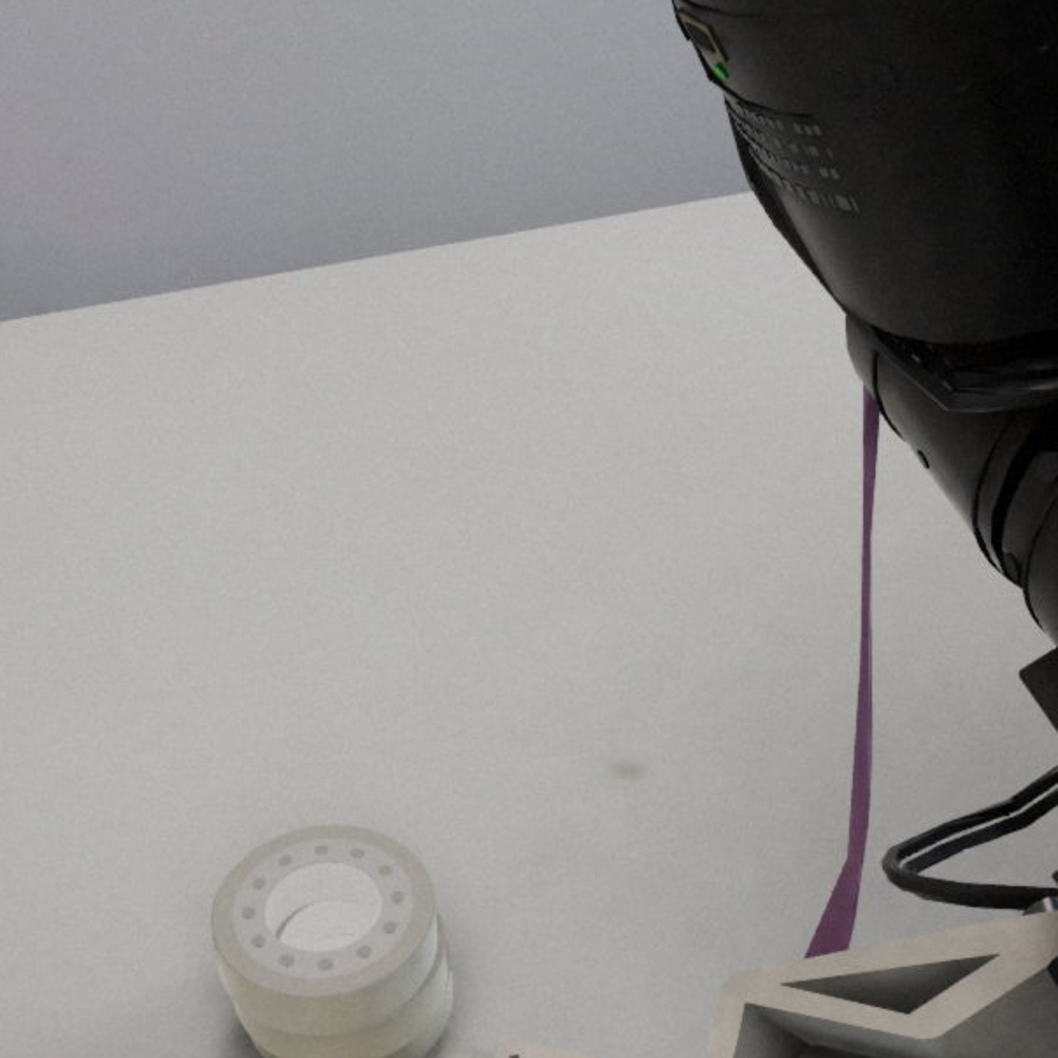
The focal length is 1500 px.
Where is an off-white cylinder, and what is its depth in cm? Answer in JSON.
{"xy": [285, 971], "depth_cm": 31.0}
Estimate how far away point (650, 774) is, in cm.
41.1
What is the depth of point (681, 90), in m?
1.907
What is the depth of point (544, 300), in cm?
64.3
